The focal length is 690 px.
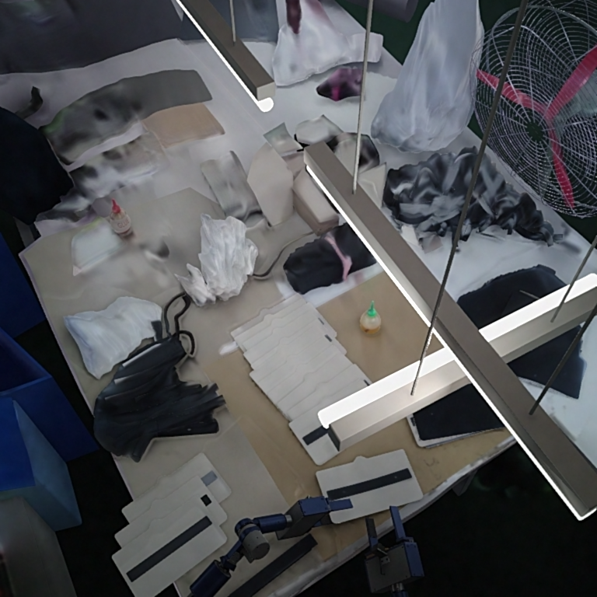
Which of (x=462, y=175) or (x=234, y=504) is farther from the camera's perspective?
(x=462, y=175)

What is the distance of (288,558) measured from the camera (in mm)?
1903

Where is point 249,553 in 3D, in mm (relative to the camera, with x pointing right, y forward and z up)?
(-120, 1690, -622)

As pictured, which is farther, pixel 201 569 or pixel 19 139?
pixel 19 139

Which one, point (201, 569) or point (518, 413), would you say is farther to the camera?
point (201, 569)

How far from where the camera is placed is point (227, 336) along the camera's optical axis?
232.6 centimetres

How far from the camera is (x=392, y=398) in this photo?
3.798ft

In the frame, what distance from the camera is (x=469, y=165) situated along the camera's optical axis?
2.613 meters

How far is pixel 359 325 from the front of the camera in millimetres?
2348

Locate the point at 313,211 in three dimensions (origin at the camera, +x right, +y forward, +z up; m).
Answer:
(0.055, 2.533, 0.319)

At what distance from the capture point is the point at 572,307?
4.132 feet

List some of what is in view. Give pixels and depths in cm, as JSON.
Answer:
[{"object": "white plastic bag", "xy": [109, 348], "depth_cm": 223.3}, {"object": "white rectangular panel", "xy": [396, 489], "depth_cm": 201.8}, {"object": "fan", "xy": [574, 99], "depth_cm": 240.8}]

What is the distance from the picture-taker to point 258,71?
146.9 cm

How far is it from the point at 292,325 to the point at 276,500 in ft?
1.940

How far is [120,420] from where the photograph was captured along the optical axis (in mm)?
2126

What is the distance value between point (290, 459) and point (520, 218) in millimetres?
1239

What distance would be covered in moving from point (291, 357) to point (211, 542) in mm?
623

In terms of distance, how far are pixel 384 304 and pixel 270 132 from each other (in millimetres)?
778
